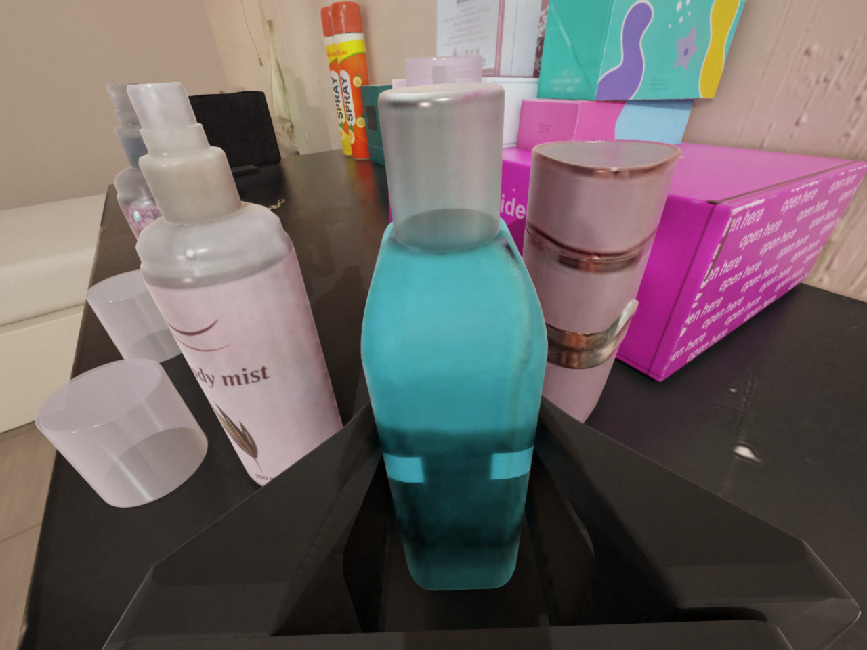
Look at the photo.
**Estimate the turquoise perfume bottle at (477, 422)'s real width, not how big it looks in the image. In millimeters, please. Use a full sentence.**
Measured across, the turquoise perfume bottle at (477, 422) comes to 31 mm.

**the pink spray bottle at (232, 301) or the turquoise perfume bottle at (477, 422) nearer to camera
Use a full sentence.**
Weighing the pink spray bottle at (232, 301) against the turquoise perfume bottle at (477, 422) for camera distance, the nearer is the turquoise perfume bottle.

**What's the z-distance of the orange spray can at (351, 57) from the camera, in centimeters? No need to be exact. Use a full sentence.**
Seen from the camera, the orange spray can at (351, 57) lies at a depth of 75 cm.

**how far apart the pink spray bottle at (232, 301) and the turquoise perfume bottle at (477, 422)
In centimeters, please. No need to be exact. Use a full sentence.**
The direct distance between the pink spray bottle at (232, 301) and the turquoise perfume bottle at (477, 422) works out to 10 cm.

